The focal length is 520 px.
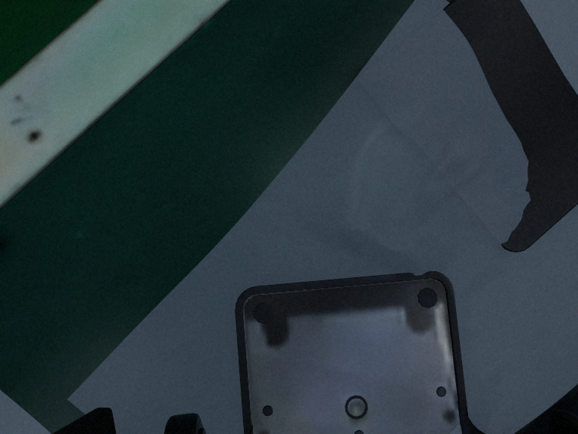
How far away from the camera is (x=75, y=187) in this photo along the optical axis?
0.979 feet

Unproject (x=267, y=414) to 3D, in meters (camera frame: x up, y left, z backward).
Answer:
(-0.109, 0.012, -0.287)

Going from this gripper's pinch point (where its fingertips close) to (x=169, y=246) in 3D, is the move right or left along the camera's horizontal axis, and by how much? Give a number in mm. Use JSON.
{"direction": "left", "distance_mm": 77}

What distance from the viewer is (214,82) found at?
311 mm

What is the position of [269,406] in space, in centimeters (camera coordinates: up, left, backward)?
(-10.5, 1.1, -28.7)

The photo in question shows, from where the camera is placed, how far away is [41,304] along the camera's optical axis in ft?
0.952

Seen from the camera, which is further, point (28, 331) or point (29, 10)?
point (29, 10)

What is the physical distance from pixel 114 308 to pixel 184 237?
0.055 meters

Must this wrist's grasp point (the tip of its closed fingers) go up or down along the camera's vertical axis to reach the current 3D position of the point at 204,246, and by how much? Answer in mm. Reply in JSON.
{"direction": "up", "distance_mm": 28}

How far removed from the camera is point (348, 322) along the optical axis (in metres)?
0.296

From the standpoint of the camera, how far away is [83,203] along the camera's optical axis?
29.8cm

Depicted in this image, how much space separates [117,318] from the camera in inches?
11.52

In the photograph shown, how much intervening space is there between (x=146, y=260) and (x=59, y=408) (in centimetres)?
9.3

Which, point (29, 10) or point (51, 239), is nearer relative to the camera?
point (51, 239)

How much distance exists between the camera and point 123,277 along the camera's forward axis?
0.969 ft

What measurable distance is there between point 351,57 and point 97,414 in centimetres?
26.9

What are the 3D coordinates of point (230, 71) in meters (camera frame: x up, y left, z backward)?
(0.088, 0.035, -0.313)

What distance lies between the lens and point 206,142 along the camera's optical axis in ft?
1.008

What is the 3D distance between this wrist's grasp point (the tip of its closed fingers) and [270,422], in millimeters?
193

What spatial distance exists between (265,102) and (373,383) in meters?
0.176

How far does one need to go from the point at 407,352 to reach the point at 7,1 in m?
0.318

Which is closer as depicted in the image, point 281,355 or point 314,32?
point 281,355

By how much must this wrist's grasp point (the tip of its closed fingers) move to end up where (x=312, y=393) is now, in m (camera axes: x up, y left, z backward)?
(-0.054, -0.005, -0.183)

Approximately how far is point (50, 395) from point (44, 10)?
0.228m

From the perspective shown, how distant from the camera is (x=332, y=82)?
31.7 centimetres
